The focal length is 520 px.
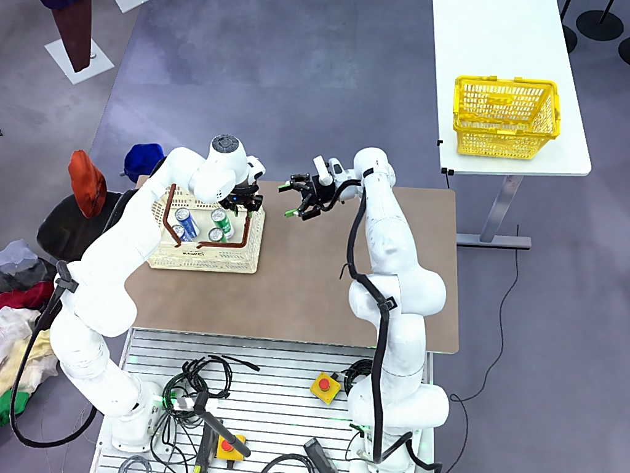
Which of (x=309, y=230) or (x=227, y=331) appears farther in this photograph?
(x=309, y=230)

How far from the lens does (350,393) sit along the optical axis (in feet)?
4.423

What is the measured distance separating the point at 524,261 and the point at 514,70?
3.353 ft

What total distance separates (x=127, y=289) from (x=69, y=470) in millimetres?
1163

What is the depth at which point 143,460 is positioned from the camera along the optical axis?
5.431ft

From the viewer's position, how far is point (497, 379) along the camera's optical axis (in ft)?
8.001

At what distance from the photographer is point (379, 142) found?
3.139 metres

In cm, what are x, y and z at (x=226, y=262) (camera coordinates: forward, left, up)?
(175.5, 29.9, -8.8)

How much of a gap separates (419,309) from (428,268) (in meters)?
0.607

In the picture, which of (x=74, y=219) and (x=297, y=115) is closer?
(x=74, y=219)

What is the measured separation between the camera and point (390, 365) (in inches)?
46.51

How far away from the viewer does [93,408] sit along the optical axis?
1.545 meters

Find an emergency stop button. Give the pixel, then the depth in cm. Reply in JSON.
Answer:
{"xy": [323, 384], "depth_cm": 163.9}

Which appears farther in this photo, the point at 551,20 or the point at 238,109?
the point at 238,109

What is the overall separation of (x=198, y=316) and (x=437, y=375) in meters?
1.270

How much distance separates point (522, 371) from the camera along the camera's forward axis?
2447 millimetres

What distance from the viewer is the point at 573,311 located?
2.563 metres

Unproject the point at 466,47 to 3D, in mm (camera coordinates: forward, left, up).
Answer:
(2227, -646, 806)

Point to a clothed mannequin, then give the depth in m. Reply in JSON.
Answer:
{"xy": [59, 7], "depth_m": 2.754}

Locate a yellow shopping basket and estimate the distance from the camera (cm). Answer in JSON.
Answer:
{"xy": [551, 90], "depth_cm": 185.6}
